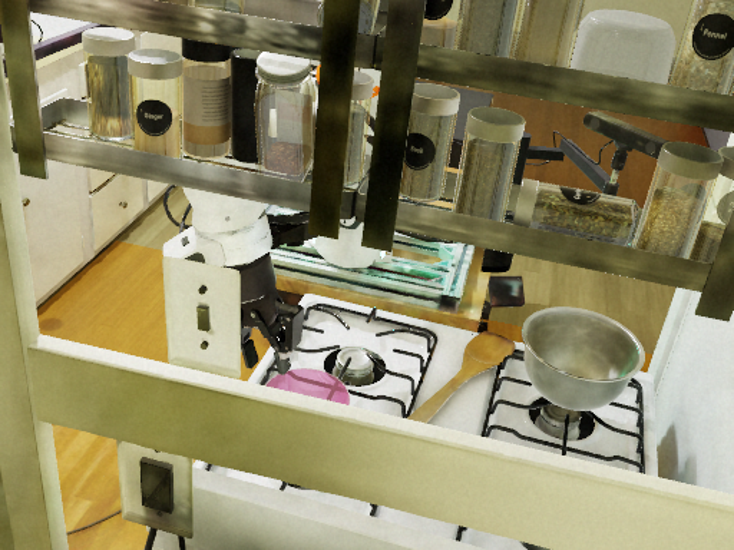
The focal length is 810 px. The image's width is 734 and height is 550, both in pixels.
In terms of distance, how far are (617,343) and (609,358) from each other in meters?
0.029

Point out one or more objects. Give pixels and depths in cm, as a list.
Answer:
- ginger jar (167,129): 67.4 cm
- spice jar (680,221): 59.7 cm
- steel mixing bowl (591,350): 126.0 cm

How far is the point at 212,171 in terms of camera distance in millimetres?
668

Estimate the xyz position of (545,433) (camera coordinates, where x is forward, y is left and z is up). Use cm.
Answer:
(123.5, -27.2, -24.2)

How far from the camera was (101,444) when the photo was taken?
7.702 ft

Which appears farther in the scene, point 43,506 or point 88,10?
point 43,506

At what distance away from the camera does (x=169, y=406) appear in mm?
799

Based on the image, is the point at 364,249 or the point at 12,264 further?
the point at 364,249

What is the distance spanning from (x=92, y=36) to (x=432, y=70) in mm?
304

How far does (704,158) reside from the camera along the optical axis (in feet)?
1.914

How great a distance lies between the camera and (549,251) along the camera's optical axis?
631 millimetres

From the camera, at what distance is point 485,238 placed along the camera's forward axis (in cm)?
63.9

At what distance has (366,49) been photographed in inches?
23.09

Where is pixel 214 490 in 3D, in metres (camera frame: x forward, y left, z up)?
(0.896, 0.169, -0.239)

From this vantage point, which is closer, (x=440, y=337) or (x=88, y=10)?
(x=88, y=10)

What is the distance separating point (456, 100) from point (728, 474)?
2.083 feet

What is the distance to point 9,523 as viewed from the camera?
94.6 centimetres

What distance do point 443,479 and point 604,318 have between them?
22.54 inches
